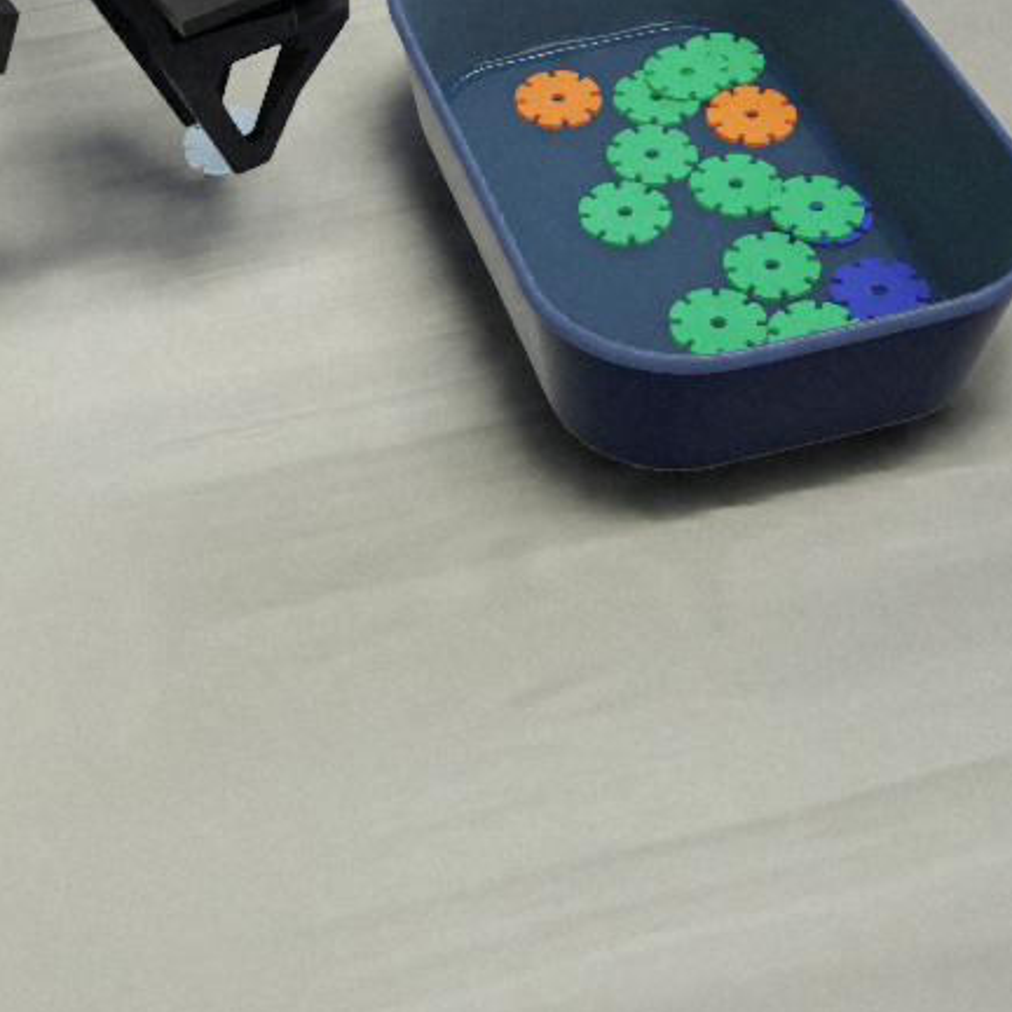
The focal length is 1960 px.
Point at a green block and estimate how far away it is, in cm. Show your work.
Pixel: (715, 172)
Endpoints: (689, 186), (779, 186)
Apparent size = 779 - 689 = 90 px
Actual size ≈ 3.2 cm
Distance from the camera = focal length · actual size / apparent size = 1960 · 3.2 / 90 = 69.7 cm
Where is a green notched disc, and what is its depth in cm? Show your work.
Pixel: (612, 230)
Endpoints: (578, 213), (669, 213)
Apparent size = 669 - 578 = 91 px
Actual size ≈ 3.3 cm
Distance from the camera = focal length · actual size / apparent size = 1960 · 3.3 / 91 = 71.1 cm
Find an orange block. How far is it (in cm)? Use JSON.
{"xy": [769, 111], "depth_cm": 73.8}
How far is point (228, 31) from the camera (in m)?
0.631
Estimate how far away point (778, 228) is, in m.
0.693
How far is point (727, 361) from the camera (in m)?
0.570
